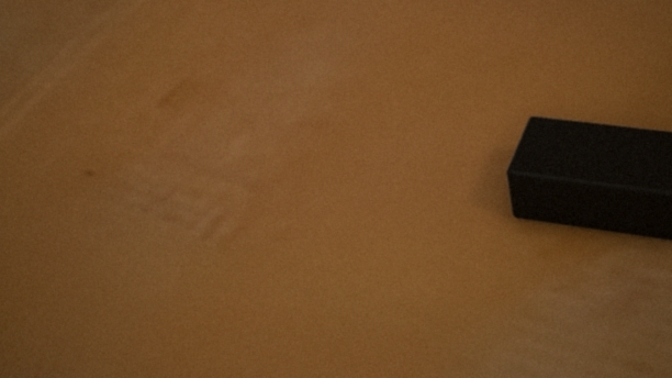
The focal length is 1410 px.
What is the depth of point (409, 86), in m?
0.474
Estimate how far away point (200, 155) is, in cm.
46.7
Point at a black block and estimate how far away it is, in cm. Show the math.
Location: (615, 197)
Edge pixels: (595, 229), (610, 124)
Size in the image = sqrt((610 - 595)^2 + (229 - 124)^2) = 106 px
True size: about 3.1 cm
Depth = focal length * true size / size in the image = 1410 * 3.1 / 106 = 41.2 cm
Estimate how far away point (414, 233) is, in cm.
42.1
